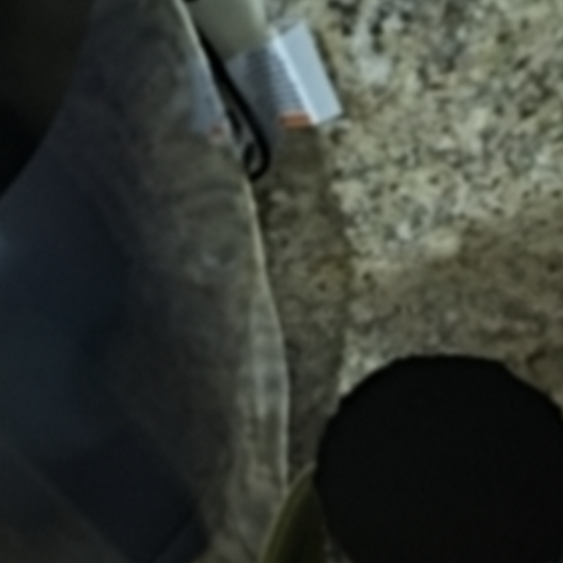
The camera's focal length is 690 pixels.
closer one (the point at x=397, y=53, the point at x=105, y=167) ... point at x=105, y=167
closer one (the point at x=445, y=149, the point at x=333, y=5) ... point at x=333, y=5
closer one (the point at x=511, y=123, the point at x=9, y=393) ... point at x=9, y=393
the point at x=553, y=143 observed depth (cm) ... 39
